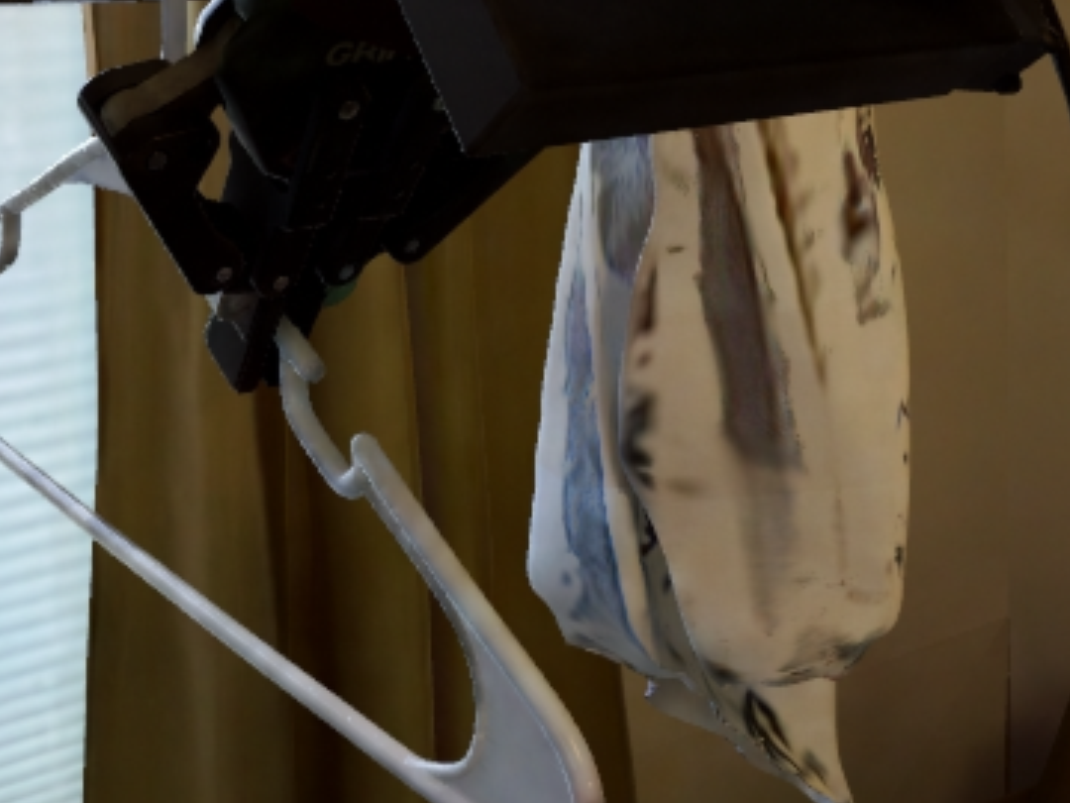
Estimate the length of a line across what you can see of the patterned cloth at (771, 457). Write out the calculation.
Actual size ≈ 12.9 cm
Edges: (538, 440), (909, 468)
Apparent size = √((909 − 538)² + (468 − 440)²) = 372 px
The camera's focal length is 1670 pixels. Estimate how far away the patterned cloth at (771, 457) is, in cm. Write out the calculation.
Distance = focal length × actual size ÷ apparent size = 1670 × 12.9 ÷ 372 = 57.9 cm
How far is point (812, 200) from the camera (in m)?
0.55
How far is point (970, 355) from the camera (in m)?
2.22
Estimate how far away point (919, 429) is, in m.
2.17
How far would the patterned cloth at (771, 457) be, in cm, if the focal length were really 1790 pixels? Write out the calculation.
Distance = focal length × actual size ÷ apparent size = 1790 × 12.9 ÷ 372 = 62.1 cm
